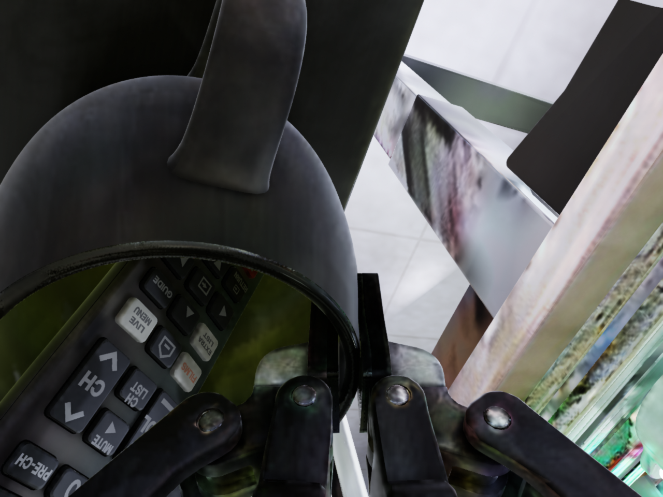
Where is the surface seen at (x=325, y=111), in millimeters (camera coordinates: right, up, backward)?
(-3, 55, -204)

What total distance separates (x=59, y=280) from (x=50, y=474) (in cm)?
8.5

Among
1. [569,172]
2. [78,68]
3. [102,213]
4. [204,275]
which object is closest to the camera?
[102,213]

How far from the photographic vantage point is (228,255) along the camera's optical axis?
0.319 feet

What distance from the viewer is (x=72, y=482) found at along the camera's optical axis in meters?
0.111

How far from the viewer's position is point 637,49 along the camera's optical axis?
318mm

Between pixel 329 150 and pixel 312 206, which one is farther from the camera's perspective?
pixel 329 150

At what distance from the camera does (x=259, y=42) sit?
98 mm

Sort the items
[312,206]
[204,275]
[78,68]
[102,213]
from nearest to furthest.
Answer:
[102,213], [312,206], [204,275], [78,68]

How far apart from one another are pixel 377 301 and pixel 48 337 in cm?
10.4

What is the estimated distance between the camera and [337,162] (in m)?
0.219

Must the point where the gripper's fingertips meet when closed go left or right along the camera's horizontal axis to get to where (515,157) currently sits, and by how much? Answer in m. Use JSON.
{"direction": "right", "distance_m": 0.142}

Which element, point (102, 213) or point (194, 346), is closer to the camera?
point (102, 213)

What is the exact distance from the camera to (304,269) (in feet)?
0.349

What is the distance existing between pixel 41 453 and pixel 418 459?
7.6 cm

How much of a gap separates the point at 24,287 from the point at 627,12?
377mm

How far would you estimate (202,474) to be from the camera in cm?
10.0

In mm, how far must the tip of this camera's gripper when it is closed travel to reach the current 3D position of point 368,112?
93

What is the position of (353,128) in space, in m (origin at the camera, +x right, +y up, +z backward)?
(0.009, 0.049, -0.211)

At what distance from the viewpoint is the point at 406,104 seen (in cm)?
58.6

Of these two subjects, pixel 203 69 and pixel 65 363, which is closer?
pixel 65 363

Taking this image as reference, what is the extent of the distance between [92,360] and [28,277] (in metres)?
0.030

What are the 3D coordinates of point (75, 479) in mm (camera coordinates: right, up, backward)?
(-56, -50, -111)

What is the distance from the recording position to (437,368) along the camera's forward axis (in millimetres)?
116

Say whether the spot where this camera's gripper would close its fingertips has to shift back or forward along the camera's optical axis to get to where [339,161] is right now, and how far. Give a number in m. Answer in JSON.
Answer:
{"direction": "forward", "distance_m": 0.071}

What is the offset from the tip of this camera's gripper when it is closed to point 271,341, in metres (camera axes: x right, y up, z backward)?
(-0.026, -0.020, -0.041)

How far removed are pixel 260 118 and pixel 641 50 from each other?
1.021ft
